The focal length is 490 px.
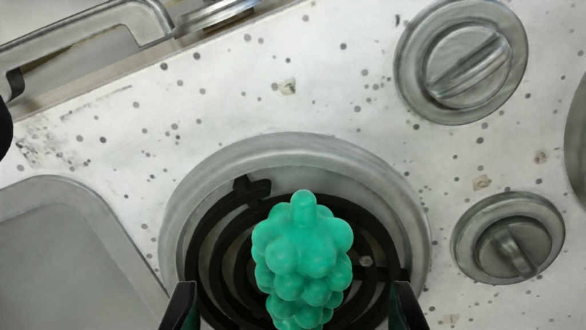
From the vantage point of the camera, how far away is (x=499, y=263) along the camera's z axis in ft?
0.773

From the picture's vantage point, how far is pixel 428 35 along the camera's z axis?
193mm

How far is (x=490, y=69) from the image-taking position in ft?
0.602

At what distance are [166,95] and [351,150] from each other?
84mm

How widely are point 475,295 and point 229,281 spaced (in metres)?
0.129

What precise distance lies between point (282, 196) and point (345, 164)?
3.2cm

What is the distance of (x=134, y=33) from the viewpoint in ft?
1.082

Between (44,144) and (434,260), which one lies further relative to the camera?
(434,260)

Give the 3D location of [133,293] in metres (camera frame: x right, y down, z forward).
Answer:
(-0.112, 0.090, 0.346)

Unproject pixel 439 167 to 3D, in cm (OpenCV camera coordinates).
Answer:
(6.7, 0.1, 22.5)

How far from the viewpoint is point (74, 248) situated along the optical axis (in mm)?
330

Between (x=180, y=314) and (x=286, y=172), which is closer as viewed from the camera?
(x=180, y=314)

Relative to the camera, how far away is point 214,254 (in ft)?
0.740

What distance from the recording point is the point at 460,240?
237mm

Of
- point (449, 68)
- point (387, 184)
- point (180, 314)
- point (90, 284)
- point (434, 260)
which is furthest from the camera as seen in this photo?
point (90, 284)

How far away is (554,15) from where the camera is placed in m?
0.195

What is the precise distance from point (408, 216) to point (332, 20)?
3.67 inches
